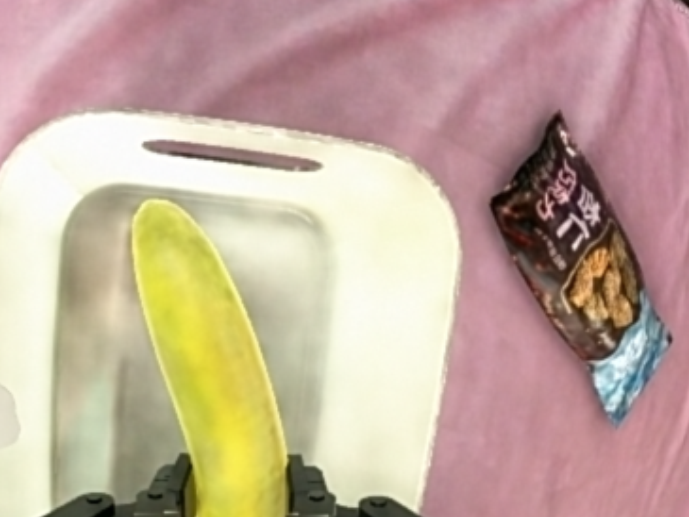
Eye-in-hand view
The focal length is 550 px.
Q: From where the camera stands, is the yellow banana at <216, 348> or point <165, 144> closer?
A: In this photo, of the yellow banana at <216, 348> and point <165, 144>, the one closer to the camera is the yellow banana at <216, 348>.
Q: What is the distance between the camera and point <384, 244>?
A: The range from the camera to point <384, 244> is 24.2 centimetres.
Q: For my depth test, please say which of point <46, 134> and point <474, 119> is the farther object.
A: Checking point <46, 134> against point <474, 119>, the farther from the camera turns out to be point <474, 119>.
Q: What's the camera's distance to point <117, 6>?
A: Seen from the camera, point <117, 6> lies at a depth of 24.9 centimetres.
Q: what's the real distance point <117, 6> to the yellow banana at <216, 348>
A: The actual distance between point <117, 6> and the yellow banana at <216, 348> is close to 19.6 centimetres.
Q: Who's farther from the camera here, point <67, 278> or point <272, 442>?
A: From the camera's viewpoint, the farther of point <67, 278> and point <272, 442> is point <67, 278>.
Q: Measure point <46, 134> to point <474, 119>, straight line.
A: The actual distance between point <46, 134> and point <474, 119> is close to 25.5 centimetres.
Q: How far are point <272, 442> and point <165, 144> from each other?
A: The segment joining point <272, 442> and point <165, 144> has a length of 16.3 centimetres.
